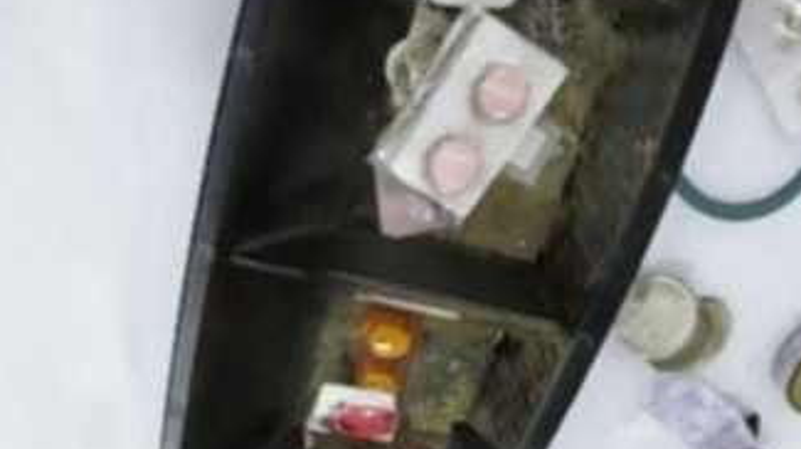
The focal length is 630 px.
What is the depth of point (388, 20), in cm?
12.4
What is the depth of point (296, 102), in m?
0.12
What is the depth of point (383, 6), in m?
0.12
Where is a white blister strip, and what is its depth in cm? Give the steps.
Location: (452, 164)
Edges: (416, 189), (519, 34)
Size in pixels = √((519 - 416)² + (189 - 34)²) = 186 px
True size ≈ 3.9 cm
Distance from the camera = focal length × true size / size in pixels = 630 × 3.9 / 186 = 13.2 cm
